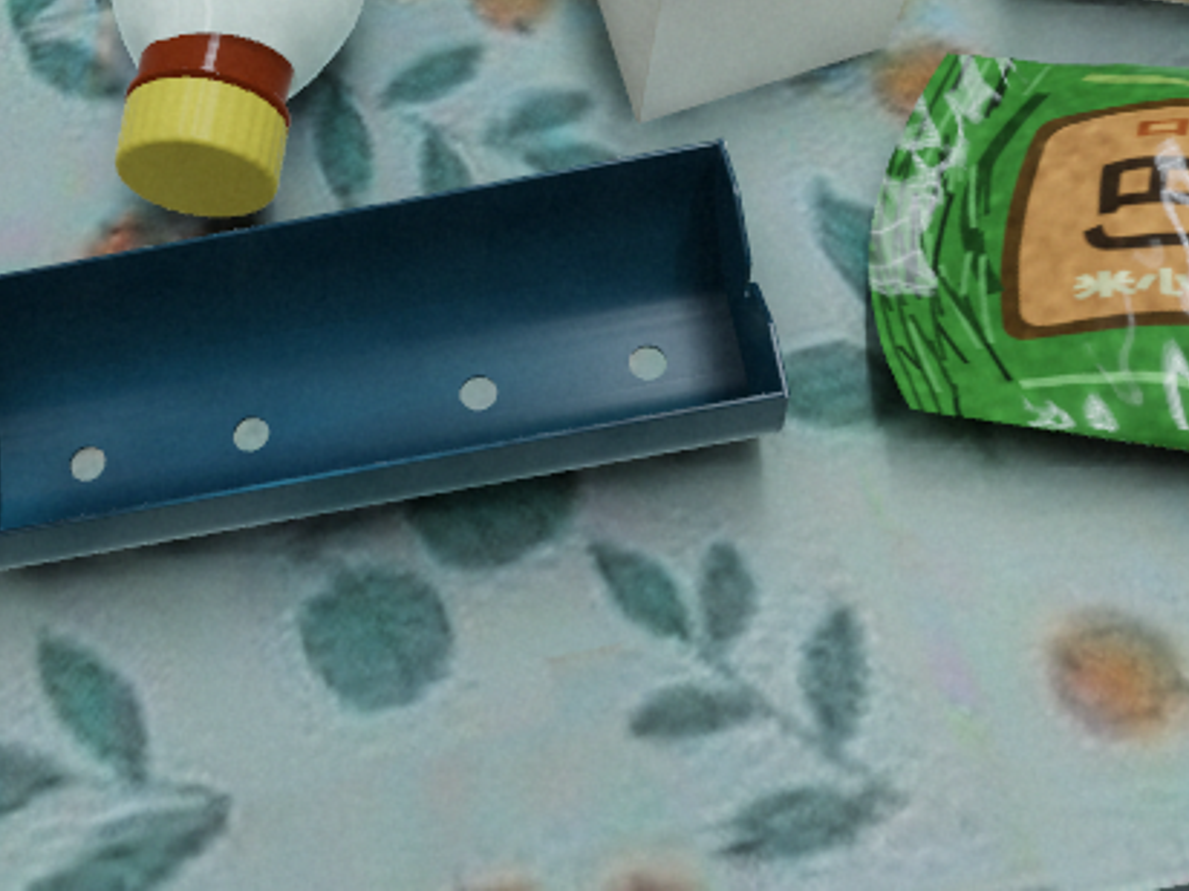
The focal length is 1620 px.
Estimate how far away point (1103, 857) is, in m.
0.30
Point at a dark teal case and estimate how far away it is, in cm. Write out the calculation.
Location: (165, 393)
Edges: (311, 216), (362, 507)
Span in pixels = √((362 − 311)² + (507 − 216)²) = 295 px
Physical span ≈ 6.1 cm
Distance = focal length × physical span / span in pixels = 1620 × 6.1 / 295 = 33.5 cm
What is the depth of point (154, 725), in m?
0.34
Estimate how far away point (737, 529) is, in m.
0.34
